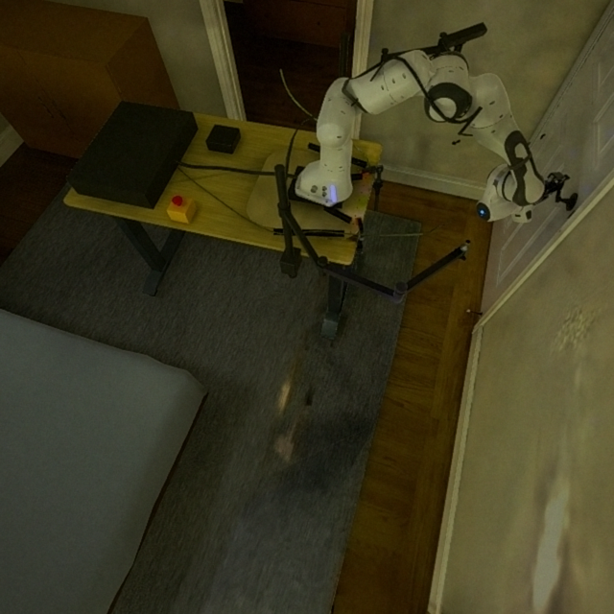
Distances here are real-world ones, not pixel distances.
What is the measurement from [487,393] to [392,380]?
493 millimetres

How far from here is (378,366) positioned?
2054mm

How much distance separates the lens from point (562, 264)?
129.3cm

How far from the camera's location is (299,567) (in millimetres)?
1667

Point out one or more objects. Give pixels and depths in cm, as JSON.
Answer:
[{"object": "emergency stop switch", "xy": [177, 207], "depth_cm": 148.1}, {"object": "small black box", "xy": [219, 133], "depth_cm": 166.2}]

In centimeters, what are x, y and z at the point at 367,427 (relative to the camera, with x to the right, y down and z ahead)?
(30.2, 59.7, 191.6)

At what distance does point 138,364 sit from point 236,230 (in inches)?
25.81

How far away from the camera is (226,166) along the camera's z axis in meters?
1.648

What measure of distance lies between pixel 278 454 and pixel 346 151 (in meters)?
1.393

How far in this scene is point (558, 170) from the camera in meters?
1.587

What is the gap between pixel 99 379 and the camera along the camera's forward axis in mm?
1511

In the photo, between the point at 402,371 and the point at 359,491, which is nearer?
the point at 359,491

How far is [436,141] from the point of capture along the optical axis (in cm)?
226.5

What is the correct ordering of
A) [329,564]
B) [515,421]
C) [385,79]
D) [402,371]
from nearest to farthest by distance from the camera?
[385,79] < [515,421] < [329,564] < [402,371]

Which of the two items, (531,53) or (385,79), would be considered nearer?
(385,79)

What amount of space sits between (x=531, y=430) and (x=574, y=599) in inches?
18.21

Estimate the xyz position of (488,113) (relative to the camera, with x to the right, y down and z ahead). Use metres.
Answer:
(0.494, -0.525, 1.050)

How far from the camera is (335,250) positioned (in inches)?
56.74
